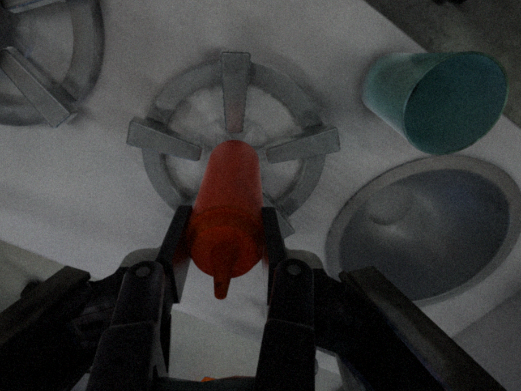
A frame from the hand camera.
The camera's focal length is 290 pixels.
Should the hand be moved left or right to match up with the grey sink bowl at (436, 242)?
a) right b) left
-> a
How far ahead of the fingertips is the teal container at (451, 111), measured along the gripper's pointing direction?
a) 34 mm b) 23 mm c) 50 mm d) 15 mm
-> c
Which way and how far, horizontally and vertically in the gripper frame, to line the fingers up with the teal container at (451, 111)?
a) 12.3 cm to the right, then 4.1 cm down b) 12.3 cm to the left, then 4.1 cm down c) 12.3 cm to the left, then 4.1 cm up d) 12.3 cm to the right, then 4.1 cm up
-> d
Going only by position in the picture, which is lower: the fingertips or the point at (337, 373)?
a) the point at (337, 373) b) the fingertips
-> a
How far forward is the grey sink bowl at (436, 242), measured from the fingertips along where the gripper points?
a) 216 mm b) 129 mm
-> b
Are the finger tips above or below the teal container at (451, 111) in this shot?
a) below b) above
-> a
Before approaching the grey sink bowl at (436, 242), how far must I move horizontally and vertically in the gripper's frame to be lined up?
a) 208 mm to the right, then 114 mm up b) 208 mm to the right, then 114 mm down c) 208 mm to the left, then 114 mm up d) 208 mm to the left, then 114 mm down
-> b
